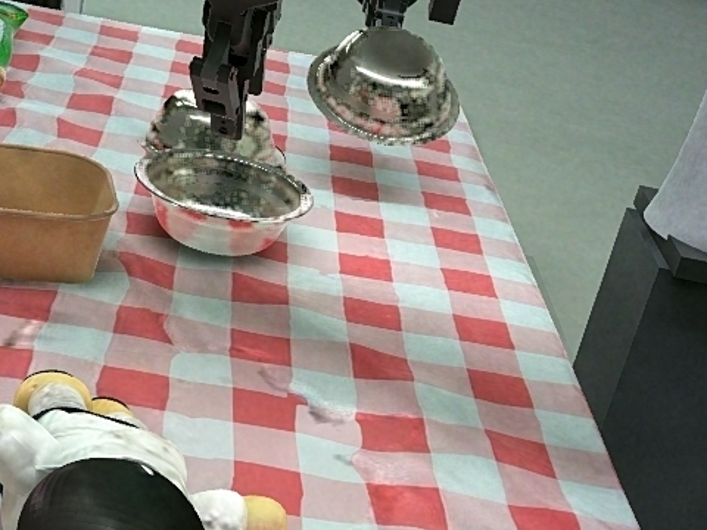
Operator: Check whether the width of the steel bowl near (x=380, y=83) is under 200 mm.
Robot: yes
